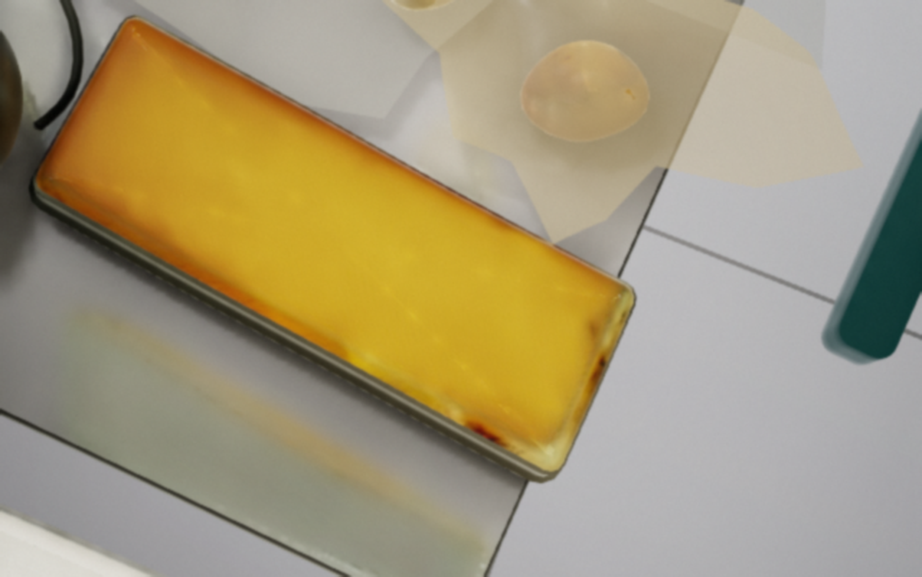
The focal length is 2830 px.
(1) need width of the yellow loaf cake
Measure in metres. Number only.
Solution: 0.11
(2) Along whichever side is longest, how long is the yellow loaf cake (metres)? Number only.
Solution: 0.30
